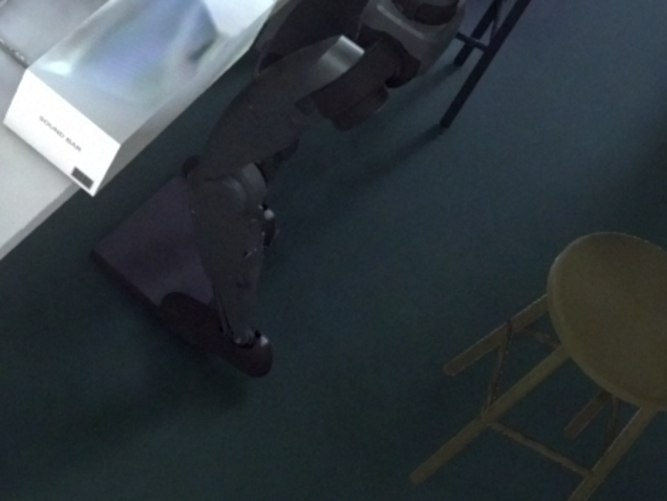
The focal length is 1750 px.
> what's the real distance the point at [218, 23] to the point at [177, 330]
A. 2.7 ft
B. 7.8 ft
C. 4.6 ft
A. 2.7 ft
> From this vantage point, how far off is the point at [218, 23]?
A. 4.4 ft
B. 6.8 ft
B. 6.8 ft
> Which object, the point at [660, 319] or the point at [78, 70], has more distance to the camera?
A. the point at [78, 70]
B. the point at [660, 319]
B. the point at [660, 319]
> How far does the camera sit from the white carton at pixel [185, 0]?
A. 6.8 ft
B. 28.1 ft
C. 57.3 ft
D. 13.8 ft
A. 6.8 ft
